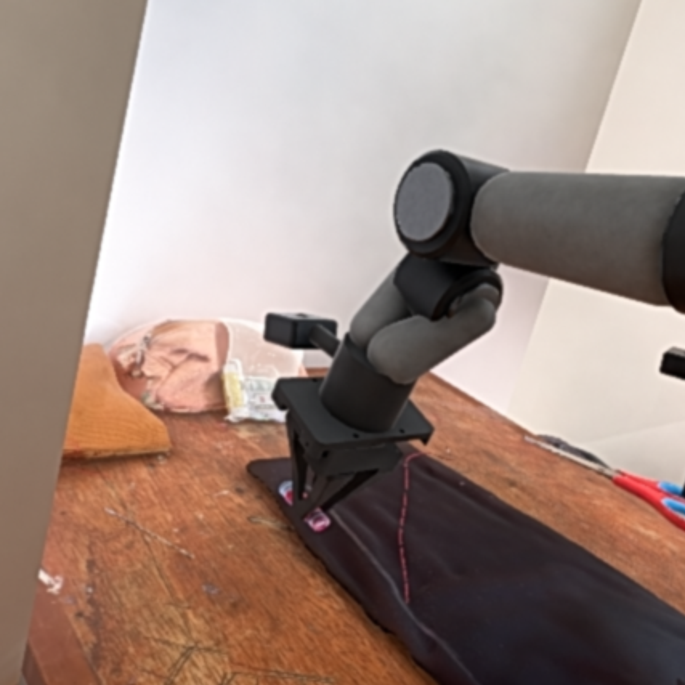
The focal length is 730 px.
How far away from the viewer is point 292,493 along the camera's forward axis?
0.544 m

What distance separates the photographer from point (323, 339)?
1.726 ft

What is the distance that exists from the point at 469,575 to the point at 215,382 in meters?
0.325

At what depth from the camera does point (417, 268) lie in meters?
0.459

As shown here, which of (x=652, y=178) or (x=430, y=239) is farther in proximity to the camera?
(x=430, y=239)

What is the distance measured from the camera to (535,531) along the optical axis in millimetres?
681

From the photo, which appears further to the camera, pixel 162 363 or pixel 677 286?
pixel 162 363

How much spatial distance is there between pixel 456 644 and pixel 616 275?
0.976 ft

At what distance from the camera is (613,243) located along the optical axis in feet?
1.054

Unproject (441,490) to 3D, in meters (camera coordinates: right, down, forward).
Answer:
(0.097, 0.141, 0.713)

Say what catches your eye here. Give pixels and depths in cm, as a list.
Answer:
- dark garment (512,652): 51.1 cm

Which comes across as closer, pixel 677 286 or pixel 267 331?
pixel 677 286

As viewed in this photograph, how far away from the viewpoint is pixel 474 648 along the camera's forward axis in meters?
0.504

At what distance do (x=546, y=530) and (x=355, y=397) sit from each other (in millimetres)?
317

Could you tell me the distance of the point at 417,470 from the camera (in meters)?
0.744

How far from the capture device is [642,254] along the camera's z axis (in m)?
0.311

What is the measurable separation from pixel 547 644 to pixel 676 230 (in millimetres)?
347

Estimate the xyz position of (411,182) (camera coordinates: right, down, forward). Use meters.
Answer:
(0.041, -0.095, 0.423)
